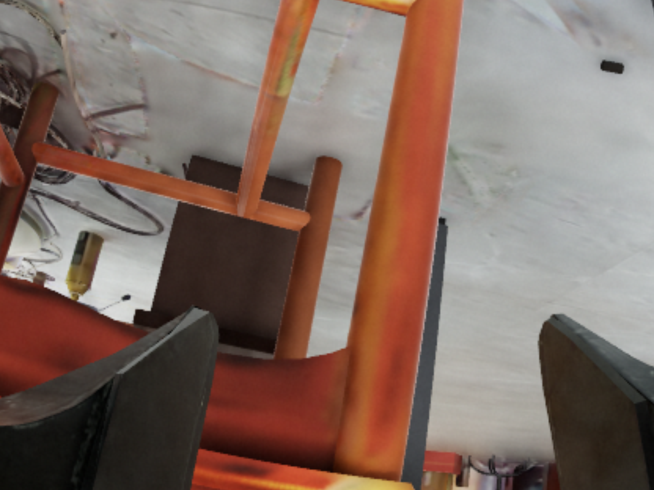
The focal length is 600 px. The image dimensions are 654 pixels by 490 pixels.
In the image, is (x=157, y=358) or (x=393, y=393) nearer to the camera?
(x=157, y=358)

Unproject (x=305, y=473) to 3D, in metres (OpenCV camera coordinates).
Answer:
(-0.010, 0.100, 0.252)

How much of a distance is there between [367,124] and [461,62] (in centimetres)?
16.0

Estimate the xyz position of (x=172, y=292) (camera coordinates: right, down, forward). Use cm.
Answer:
(-19.7, 6.1, 75.0)

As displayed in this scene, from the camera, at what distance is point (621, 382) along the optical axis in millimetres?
93

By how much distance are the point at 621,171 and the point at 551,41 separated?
0.26 m

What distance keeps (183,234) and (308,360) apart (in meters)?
0.53

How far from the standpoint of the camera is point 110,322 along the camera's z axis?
0.893 ft

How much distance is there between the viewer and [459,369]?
1848 millimetres

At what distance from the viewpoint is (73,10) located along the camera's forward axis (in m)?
0.57

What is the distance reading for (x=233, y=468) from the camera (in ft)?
0.80

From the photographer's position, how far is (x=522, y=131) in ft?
2.15

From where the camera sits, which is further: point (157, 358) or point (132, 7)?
point (132, 7)

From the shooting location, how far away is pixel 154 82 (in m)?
0.68

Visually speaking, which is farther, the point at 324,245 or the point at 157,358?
the point at 324,245

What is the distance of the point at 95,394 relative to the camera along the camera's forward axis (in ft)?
0.30

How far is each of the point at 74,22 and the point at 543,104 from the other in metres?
0.52

